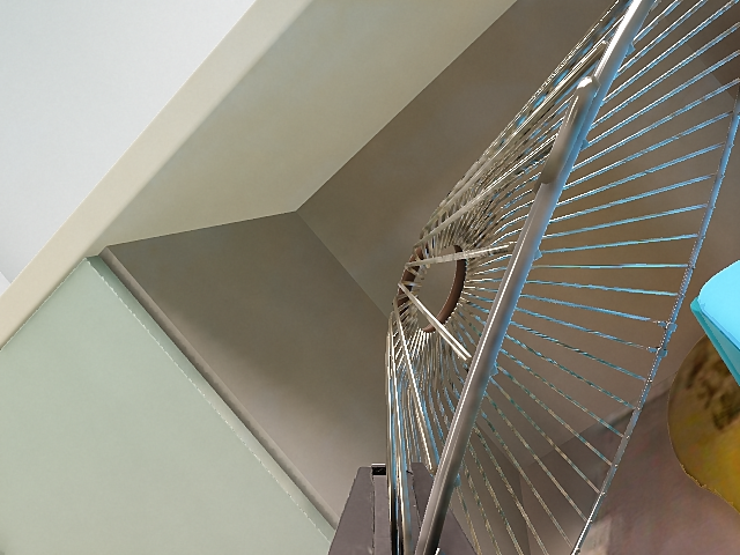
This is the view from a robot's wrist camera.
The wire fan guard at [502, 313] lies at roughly 2.1 inches from the camera.
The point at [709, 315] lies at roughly 10.6 inches from the camera.
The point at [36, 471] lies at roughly 20.9 inches from the camera.
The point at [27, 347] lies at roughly 19.9 inches from the camera.
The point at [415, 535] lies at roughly 2.9 inches from the camera.
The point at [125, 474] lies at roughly 20.0 inches from the camera.
